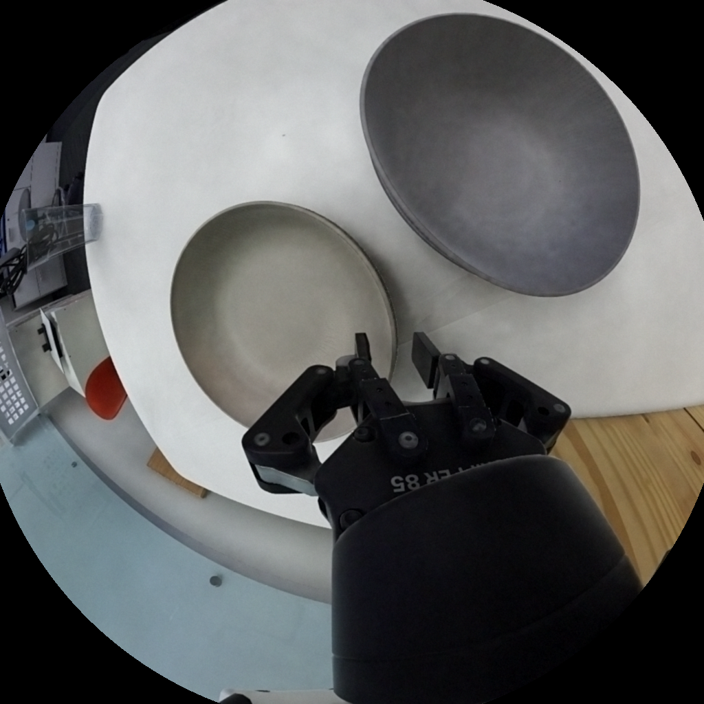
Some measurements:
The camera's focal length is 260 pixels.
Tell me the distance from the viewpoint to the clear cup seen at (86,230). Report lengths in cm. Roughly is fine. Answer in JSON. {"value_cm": 21}
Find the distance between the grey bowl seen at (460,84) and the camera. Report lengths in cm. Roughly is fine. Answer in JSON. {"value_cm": 10}
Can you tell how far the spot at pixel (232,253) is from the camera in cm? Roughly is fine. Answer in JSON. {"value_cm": 21}
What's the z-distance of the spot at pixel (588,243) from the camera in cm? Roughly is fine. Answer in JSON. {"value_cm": 11}
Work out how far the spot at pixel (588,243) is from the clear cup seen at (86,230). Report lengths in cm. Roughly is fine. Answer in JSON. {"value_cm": 59}
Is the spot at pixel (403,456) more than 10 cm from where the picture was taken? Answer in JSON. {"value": false}
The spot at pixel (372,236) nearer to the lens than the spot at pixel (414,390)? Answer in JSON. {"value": true}
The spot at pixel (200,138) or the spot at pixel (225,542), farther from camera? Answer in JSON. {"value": "spot at pixel (225,542)"}
